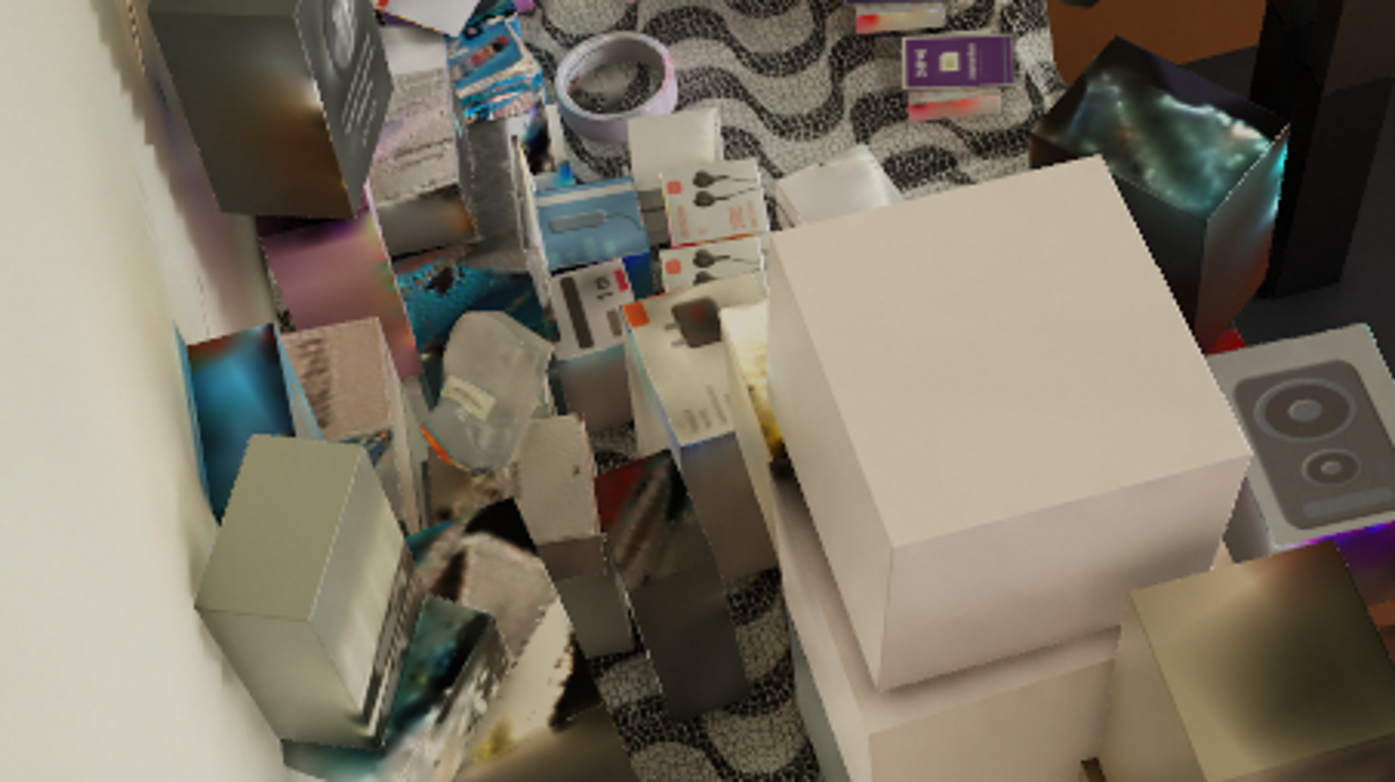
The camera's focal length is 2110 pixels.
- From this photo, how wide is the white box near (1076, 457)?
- 0.23m
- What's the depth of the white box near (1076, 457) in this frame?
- 1.02m
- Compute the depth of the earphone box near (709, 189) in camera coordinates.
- 1.60m
